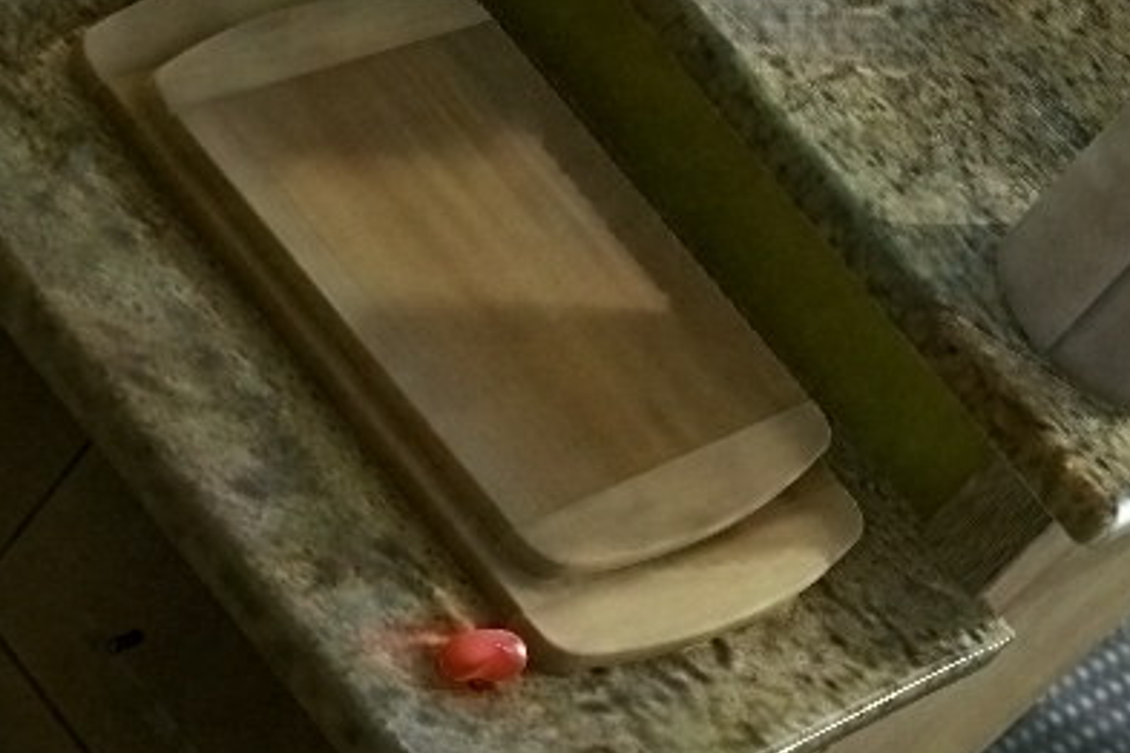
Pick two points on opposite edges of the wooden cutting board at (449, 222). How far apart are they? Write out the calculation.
Physical size ≈ 37.0 cm
Edges: (276, 11), (707, 537)
Size in the image = √((707 − 276)² + (537 − 11)²) = 680 px
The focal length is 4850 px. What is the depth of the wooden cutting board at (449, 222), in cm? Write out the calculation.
Distance from the camera = focal length × physical size ÷ size in the image = 4850 × 37.0 ÷ 680 = 263.9 cm
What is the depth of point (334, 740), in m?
2.371
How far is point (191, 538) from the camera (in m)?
2.387
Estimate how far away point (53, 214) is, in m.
2.447
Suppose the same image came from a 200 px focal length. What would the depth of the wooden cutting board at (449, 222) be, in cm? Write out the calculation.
Distance from the camera = focal length × physical size ÷ size in the image = 200 × 37.0 ÷ 680 = 10.9 cm
